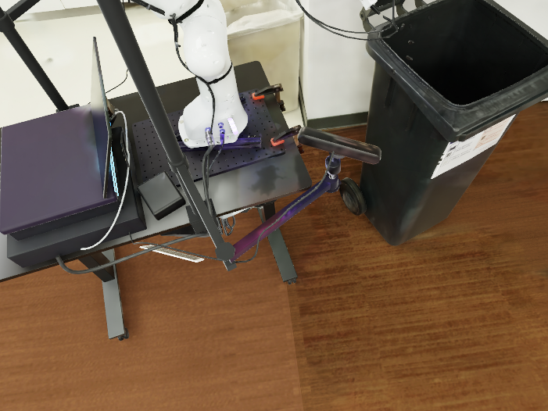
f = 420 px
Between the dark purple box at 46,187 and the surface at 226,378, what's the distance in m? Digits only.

1.10

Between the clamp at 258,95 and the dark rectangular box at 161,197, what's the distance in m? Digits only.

0.50

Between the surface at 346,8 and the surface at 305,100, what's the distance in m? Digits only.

0.63

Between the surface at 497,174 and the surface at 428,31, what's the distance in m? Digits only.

1.07

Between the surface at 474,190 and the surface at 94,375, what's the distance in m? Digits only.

2.01

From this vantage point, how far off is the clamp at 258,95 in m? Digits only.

1.47

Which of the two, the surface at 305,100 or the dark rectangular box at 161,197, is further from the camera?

surface at 305,100

